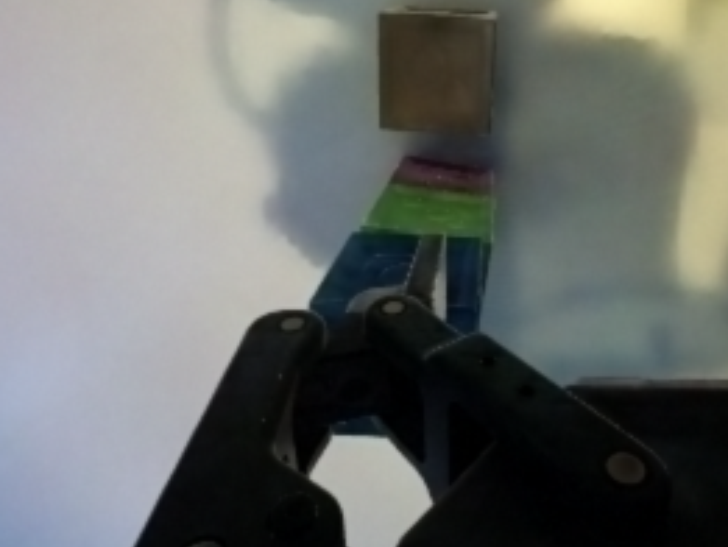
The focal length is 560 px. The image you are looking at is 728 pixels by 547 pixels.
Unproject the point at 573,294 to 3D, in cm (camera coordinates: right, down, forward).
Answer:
(13.7, 1.4, 34.6)

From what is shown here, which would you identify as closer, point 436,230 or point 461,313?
point 461,313

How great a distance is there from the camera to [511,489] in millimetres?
78

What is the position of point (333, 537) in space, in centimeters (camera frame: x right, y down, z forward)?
(-0.2, 3.0, 7.5)

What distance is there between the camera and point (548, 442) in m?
0.07

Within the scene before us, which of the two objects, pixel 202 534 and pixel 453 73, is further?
pixel 453 73

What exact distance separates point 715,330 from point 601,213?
4.58 inches

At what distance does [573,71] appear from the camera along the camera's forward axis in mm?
279

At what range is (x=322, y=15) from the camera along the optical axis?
0.30 meters

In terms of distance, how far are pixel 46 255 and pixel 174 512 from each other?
0.38m

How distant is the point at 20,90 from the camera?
365mm

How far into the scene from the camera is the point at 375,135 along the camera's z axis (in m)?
0.33

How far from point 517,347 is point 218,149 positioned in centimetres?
22.5

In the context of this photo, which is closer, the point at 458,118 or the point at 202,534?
the point at 202,534

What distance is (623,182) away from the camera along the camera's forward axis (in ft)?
0.99

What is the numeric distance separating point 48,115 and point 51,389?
0.663 ft

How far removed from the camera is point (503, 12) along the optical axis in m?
0.27

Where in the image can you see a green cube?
(397,213)

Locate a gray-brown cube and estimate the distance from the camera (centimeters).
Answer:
[450, 93], 25.2 centimeters
